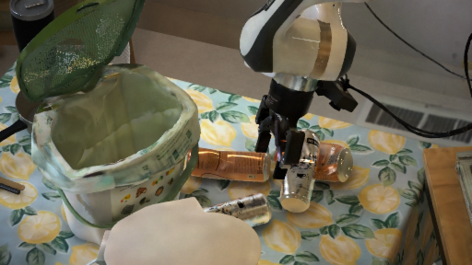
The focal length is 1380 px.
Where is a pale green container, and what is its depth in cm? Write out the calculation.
Position in the image: (131, 124)
Edge pixels: (42, 173), (183, 90)
Apparent span = √((183 - 42)² + (173 - 90)²) = 164 px
True span ≈ 30.0 cm
Depth = focal length × true span / apparent span = 1380 × 30.0 / 164 = 252.4 cm
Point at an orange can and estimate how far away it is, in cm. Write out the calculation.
Position in the image: (241, 165)
Edge pixels: (230, 180), (232, 150)
Apparent span = √((232 - 230)² + (180 - 150)²) = 30 px
True span ≈ 5.5 cm
Depth = focal length × true span / apparent span = 1380 × 5.5 / 30 = 253.0 cm
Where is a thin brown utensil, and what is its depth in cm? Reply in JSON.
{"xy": [20, 187], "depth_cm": 258.5}
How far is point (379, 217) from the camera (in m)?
2.51
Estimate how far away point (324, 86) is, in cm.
235.2
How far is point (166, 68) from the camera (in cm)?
405.9
